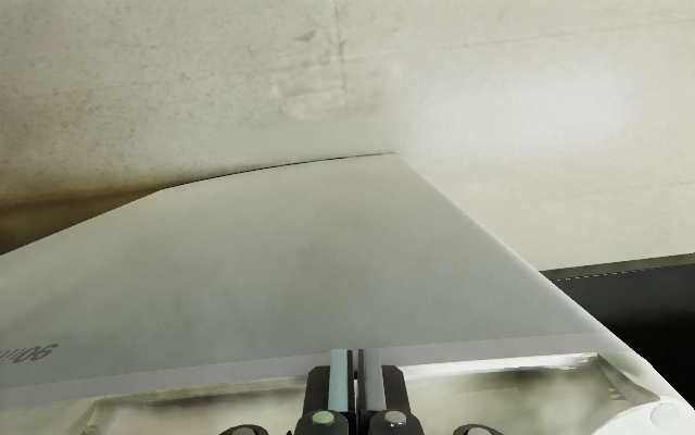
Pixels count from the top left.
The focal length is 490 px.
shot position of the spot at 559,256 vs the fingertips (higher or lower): higher
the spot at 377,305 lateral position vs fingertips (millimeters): 11 right
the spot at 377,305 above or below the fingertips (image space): above
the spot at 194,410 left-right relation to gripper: left
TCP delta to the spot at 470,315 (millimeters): 46 right, 6 up and 36 forward
